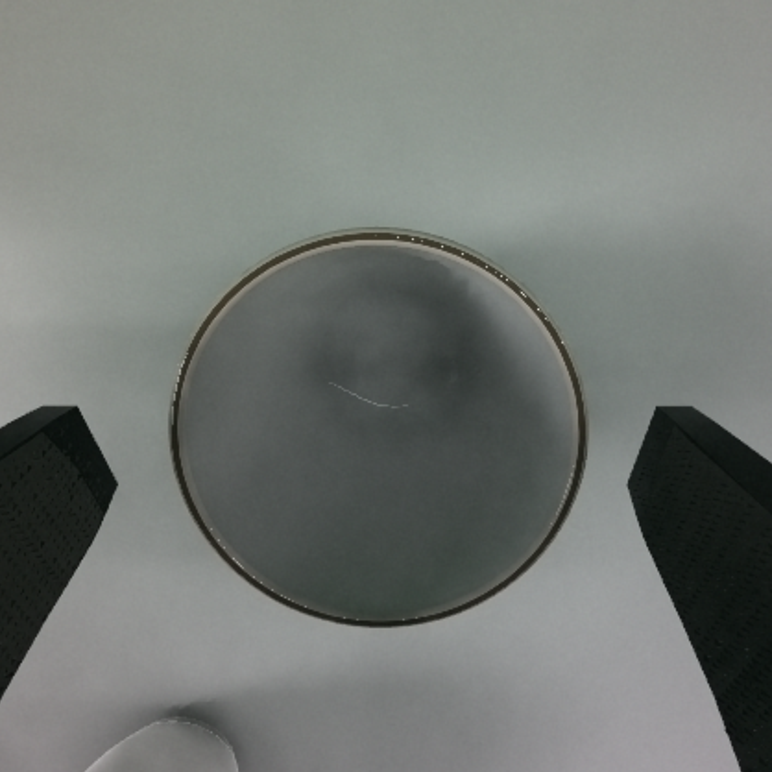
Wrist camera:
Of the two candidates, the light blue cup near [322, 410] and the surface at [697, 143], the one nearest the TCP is the light blue cup near [322, 410].
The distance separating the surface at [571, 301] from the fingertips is 9 cm.
